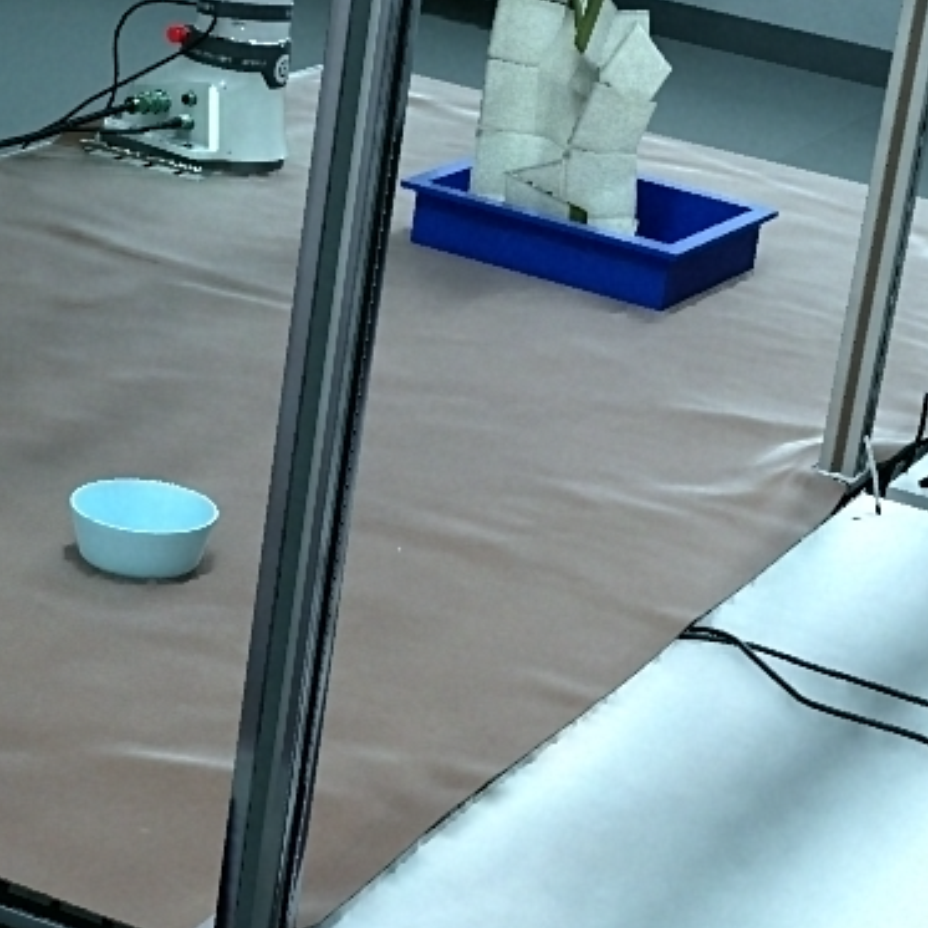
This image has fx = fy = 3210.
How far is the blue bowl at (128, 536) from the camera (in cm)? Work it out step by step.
Physical size ≈ 11.0 cm
Edge pixels: (74, 529), (211, 529)
Size in pixels = 211 − 74 = 137 px
Distance = focal length × physical size / size in pixels = 3210 × 11.0 / 137 = 257.7 cm
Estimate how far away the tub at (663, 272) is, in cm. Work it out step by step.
Physical size ≈ 41.6 cm
Edge pixels: (408, 179), (750, 269)
Size in pixels = √((750 − 408)² + (269 − 179)²) = 354 px
Distance = focal length × physical size / size in pixels = 3210 × 41.6 / 354 = 377.2 cm
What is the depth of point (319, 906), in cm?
212.1
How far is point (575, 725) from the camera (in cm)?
248.3
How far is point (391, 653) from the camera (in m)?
2.552
